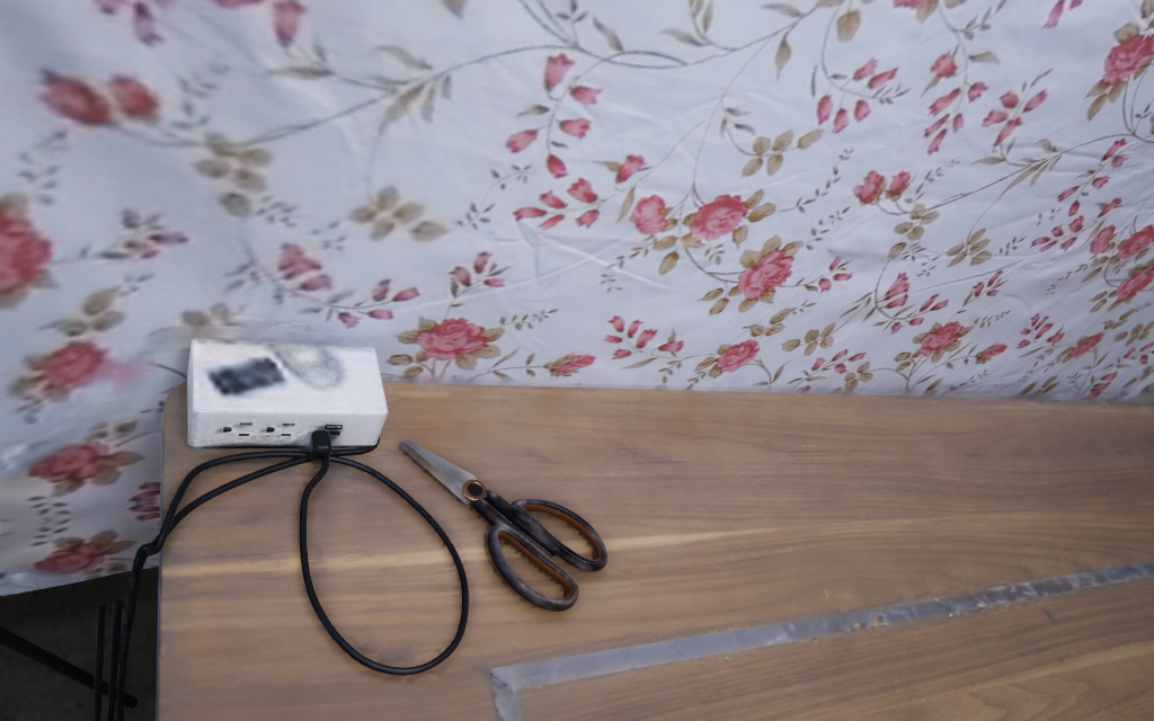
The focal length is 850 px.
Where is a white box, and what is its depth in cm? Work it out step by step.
Location: (238, 407)
Edges: (187, 393), (384, 393)
Size in the image = 384 - 187 = 197 px
Actual size ~ 14.1 cm
Depth = focal length * actual size / size in the image = 850 * 14.1 / 197 = 60.8 cm
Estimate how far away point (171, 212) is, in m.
0.555
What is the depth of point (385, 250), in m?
0.626
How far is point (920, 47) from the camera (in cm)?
63.3
